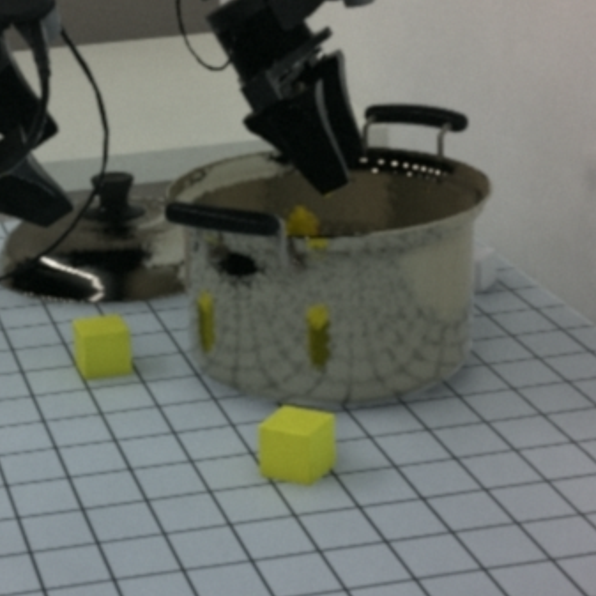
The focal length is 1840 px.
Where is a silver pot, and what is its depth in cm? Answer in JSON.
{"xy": [290, 248], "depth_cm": 116.1}
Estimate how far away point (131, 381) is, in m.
1.276
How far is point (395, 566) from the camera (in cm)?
100.1
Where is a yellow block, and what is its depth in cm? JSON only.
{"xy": [98, 361], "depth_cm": 127.8}
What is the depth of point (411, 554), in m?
1.013
